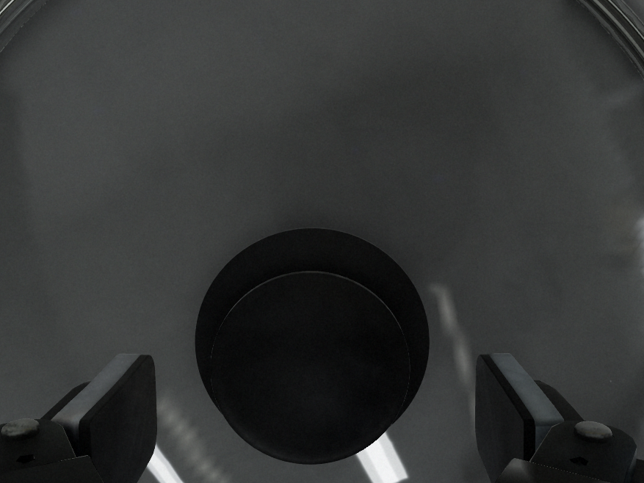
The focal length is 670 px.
Which of the two, the point at (545, 423) or the point at (273, 356), is further from the camera? Answer: The point at (273, 356)
How far is the point at (286, 336) from where the picture was taken? Answer: Approximately 14.7cm
What distance is there between the point at (4, 6) and the point at (481, 398)? Answer: Approximately 15.8cm
What's the depth to the point at (273, 255)? Answer: Approximately 16.8cm
Give me the depth of the point at (481, 398). Answer: Approximately 13.8cm
From the point at (273, 356), how far is the point at (273, 255)? Answer: Approximately 3.0cm
